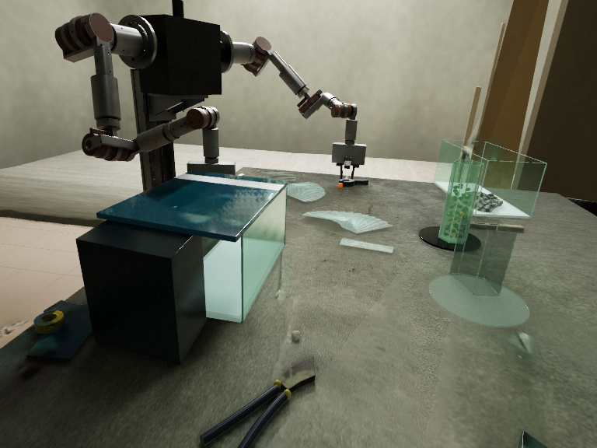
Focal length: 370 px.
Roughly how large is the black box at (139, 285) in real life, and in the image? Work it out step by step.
True size ≈ 20.7 cm
Endpoints: (128, 351), (150, 227)
Size in the image = √((150 - 128)² + (351 - 227)²) = 126 px
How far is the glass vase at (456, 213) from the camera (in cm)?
104.9
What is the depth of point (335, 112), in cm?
153.5
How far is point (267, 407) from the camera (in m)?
0.512
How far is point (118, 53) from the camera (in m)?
1.265
